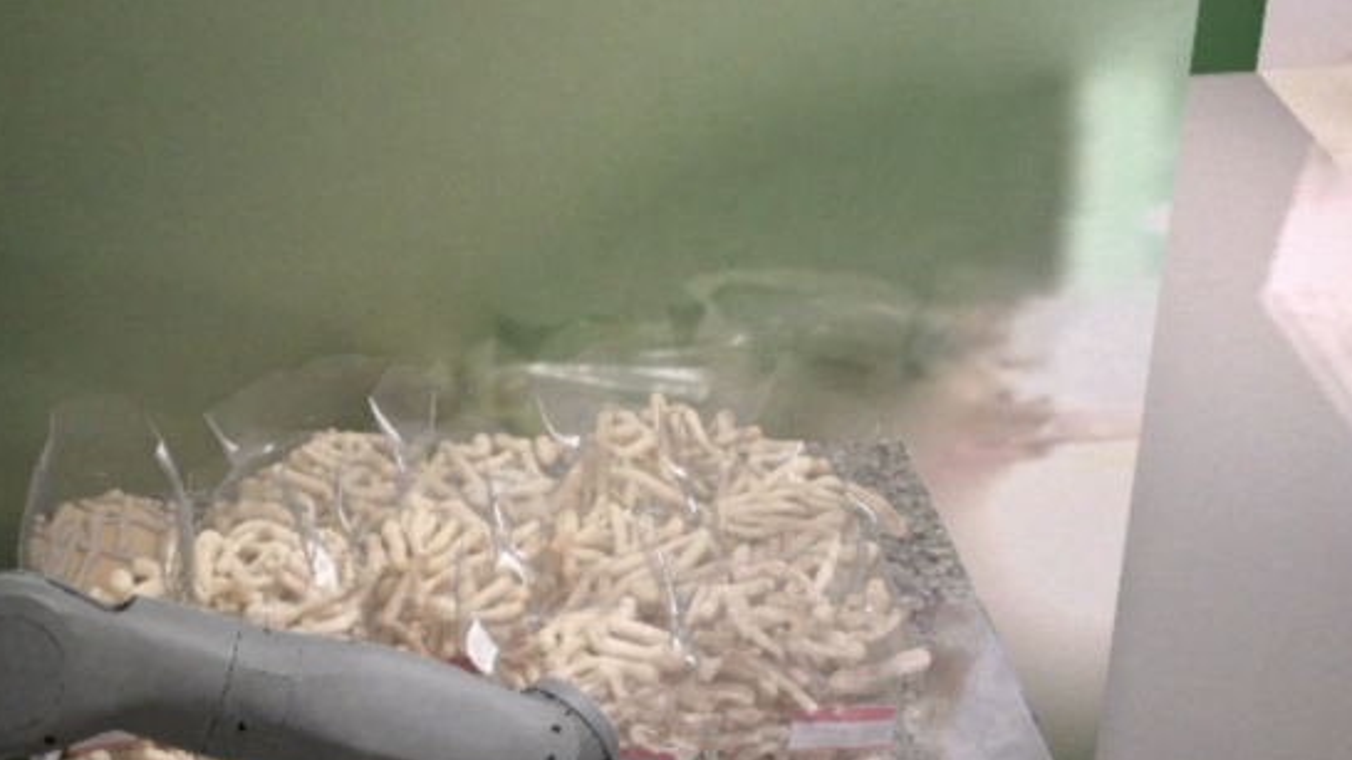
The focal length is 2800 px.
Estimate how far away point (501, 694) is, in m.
1.655
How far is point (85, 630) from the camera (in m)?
1.588
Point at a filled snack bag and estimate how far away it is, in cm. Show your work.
Location: (781, 647)
Edge pixels: (698, 689), (888, 633)
Apparent size = √((888 − 698)² + (689 − 633)²) = 198 px
True size ≈ 17.2 cm
Depth = focal length × true size ÷ apparent size = 2800 × 17.2 ÷ 198 = 243.2 cm
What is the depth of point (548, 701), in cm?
168.4
